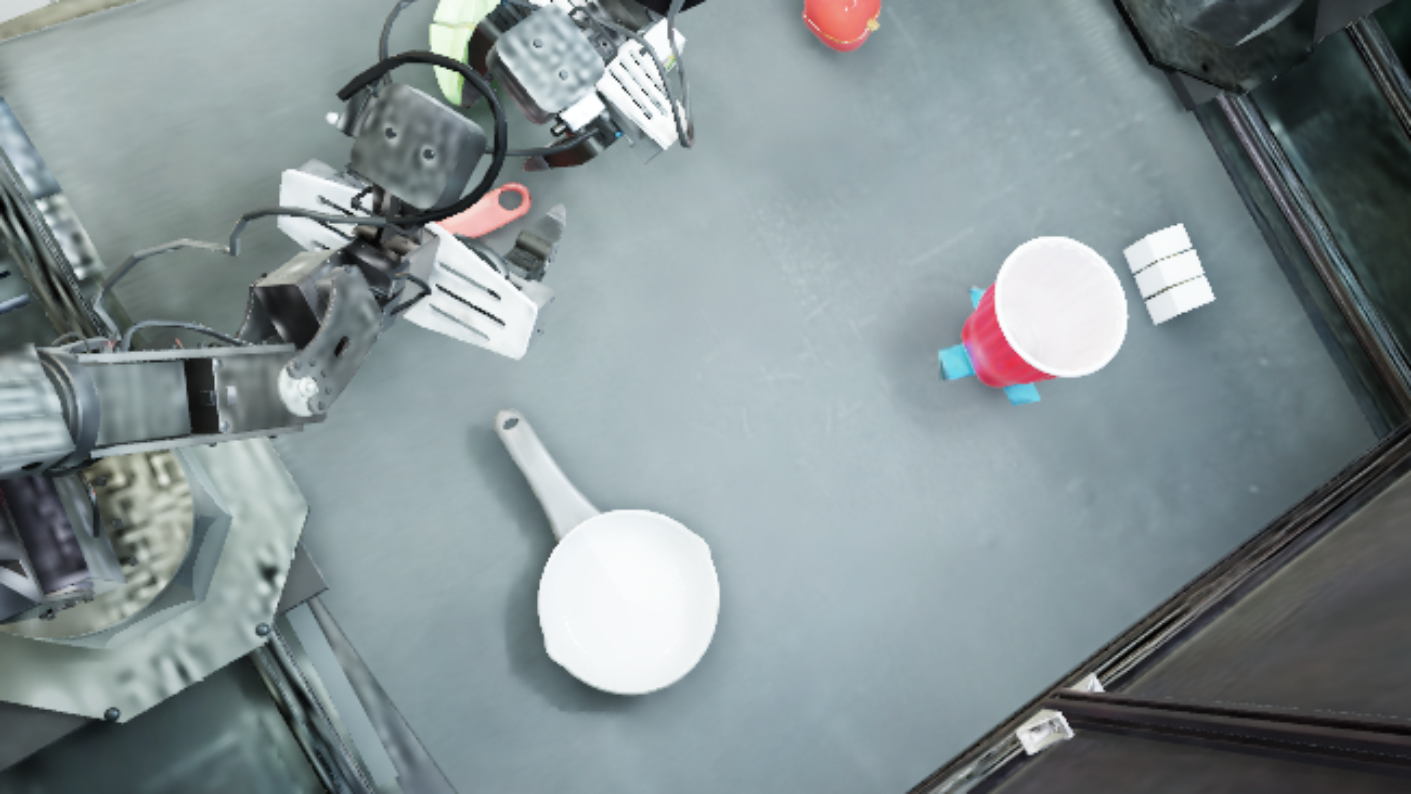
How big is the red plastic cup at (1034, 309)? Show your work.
Physical span ≈ 11.6 cm
Endpoints: (966, 319), (1124, 298)
Apparent span = √((1124 - 966)² + (319 - 298)²) = 159 px
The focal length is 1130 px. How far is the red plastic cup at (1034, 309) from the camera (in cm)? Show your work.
Distance from the camera = focal length × physical span / apparent span = 1130 × 11.6 / 159 = 82.4 cm
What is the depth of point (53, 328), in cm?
70.9
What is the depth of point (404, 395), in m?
0.759
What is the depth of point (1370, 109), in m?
1.033
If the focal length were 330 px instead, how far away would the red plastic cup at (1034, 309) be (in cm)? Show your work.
Distance from the camera = focal length × physical span / apparent span = 330 × 11.6 / 159 = 24.1 cm
